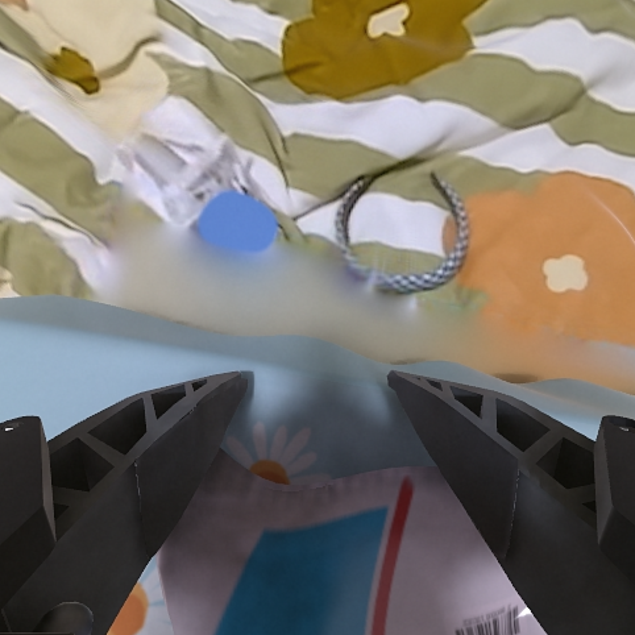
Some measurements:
Which is at a greater distance from the camera, the point at (365, 44) or the point at (262, 606)?
1) the point at (365, 44)
2) the point at (262, 606)
1)
Does the camera see the point at (316, 37) at a greater distance than the point at (511, 286)?
1) No
2) Yes
2)
Of the point at (366, 629) and the point at (598, 232), which one is farther from the camera?
1) the point at (366, 629)
2) the point at (598, 232)
2)
What's the distance from my viewpoint to the point at (28, 174)?
1) 289 millimetres
2) 529 millimetres
1)
I need the actual distance from the point at (511, 286) to the point at (316, 37), not the on-screen one.
1) 1835 millimetres
2) 870 millimetres
3) 412 millimetres
4) 3871 millimetres
3)
Give me the direct distance from the point at (262, 606) to the point at (365, 44).
1) 935 millimetres
2) 524 millimetres
2)
how far is the point at (598, 232) from the point at (28, 174) in real life
1) 618 millimetres
2) 1117 millimetres
1)
